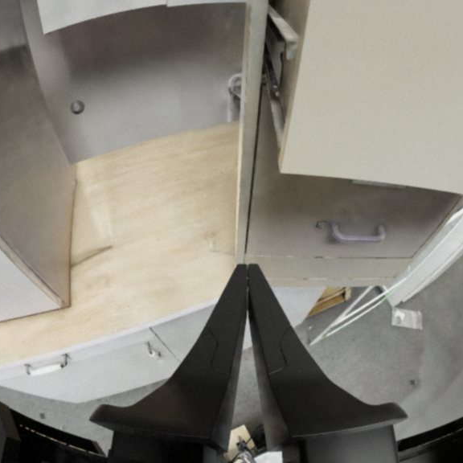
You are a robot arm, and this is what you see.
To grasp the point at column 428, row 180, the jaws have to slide right.
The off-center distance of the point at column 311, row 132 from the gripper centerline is 1.2 inches right.
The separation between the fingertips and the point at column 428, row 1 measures 5.4 inches.
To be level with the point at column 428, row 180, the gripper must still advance 1.9 inches.
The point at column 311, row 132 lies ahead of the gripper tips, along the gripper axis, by 1.7 inches.
